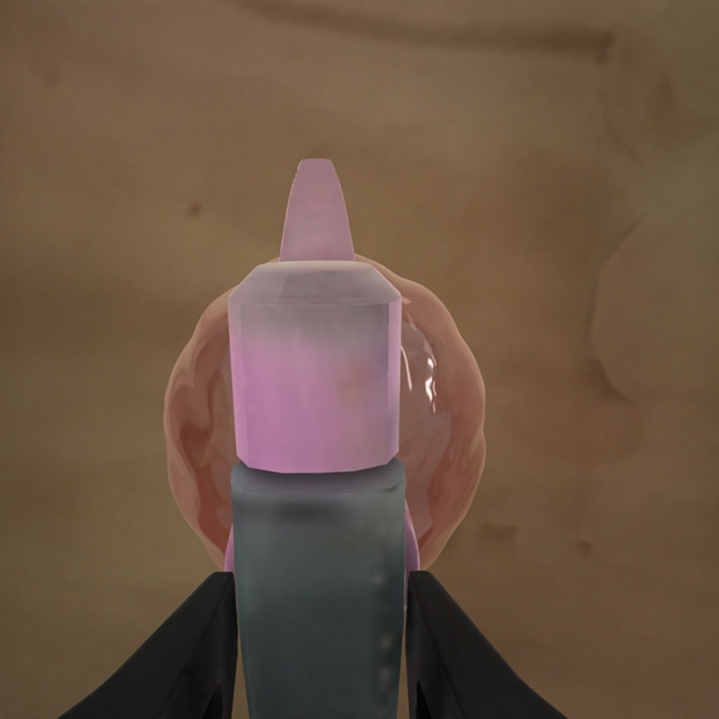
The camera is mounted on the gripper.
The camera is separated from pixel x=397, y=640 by 6.4cm.
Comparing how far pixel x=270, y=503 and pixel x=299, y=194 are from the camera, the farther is pixel x=299, y=194.
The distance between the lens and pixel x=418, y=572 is 10.3cm.
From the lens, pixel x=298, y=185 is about 10.9cm away.
